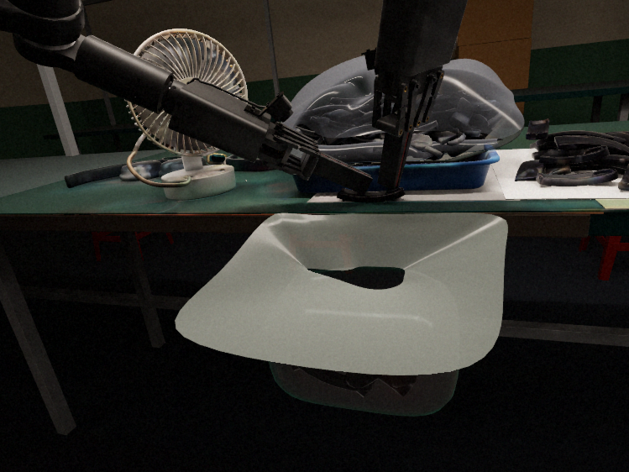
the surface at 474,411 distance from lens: 1113 millimeters
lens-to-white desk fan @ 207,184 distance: 607 millimeters
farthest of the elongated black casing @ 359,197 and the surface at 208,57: the surface at 208,57
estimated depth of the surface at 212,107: 411 millimeters
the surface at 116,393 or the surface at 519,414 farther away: the surface at 116,393
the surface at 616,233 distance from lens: 403 millimeters
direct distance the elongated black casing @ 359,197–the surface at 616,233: 269 millimeters
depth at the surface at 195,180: 600 millimeters
